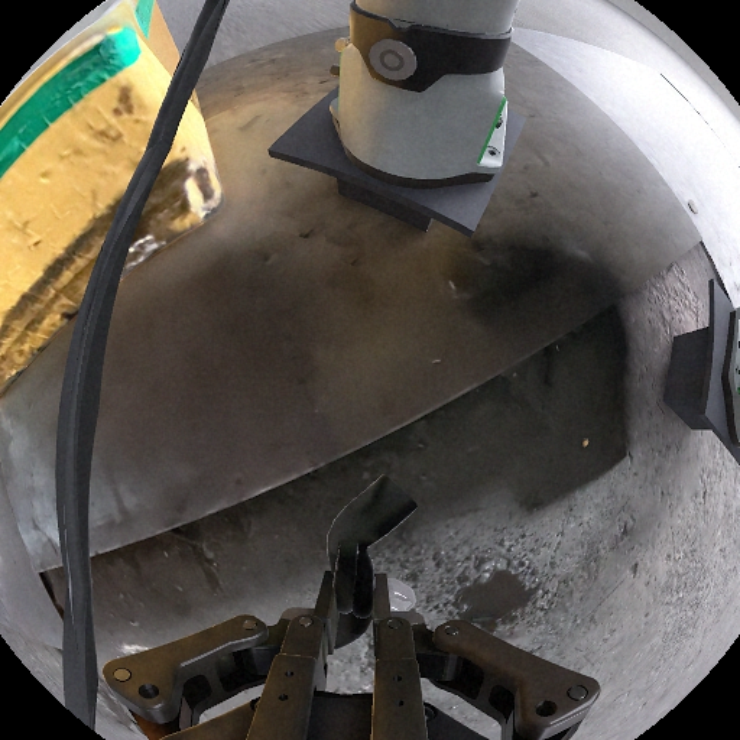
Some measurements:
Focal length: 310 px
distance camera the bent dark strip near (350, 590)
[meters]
0.104
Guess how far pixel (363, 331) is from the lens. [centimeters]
35.3
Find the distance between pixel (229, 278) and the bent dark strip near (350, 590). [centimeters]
37.3
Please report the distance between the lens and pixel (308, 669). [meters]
0.054
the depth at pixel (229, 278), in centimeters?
36.3
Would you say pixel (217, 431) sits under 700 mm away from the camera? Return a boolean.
True
